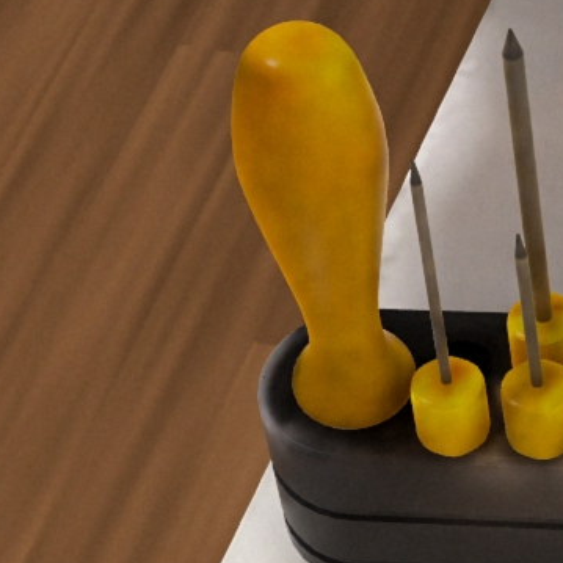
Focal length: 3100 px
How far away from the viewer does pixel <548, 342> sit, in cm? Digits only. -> 61.9
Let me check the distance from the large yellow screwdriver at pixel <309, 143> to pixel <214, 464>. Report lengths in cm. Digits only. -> 106.9
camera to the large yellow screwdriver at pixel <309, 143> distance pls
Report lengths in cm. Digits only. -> 56.5
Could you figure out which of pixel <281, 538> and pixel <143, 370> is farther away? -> pixel <143, 370>
